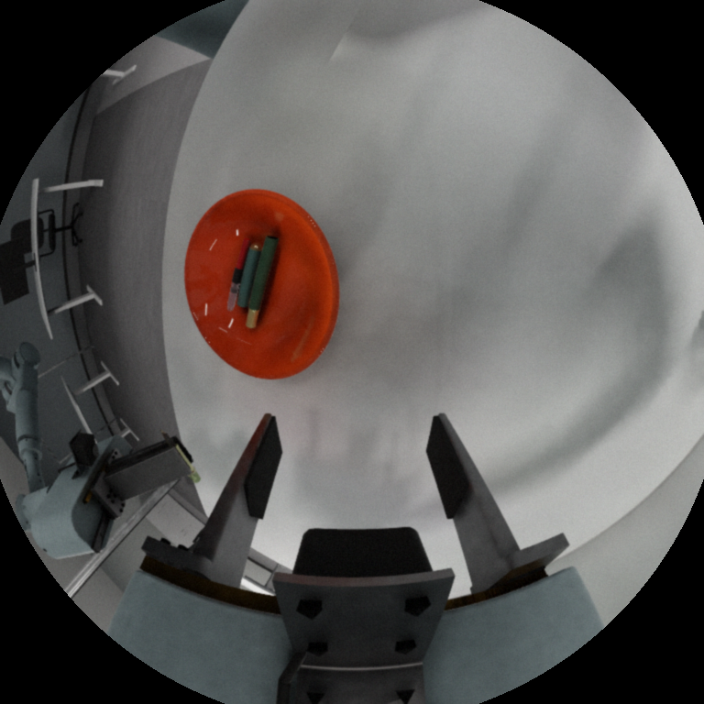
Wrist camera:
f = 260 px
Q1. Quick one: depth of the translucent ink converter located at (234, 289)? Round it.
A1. 0.21 m

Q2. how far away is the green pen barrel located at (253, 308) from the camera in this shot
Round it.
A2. 0.21 m

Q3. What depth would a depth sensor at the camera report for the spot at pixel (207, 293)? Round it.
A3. 0.21 m

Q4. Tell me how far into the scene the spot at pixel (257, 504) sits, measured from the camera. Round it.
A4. 0.10 m

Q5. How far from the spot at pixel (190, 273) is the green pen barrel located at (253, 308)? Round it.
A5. 0.07 m

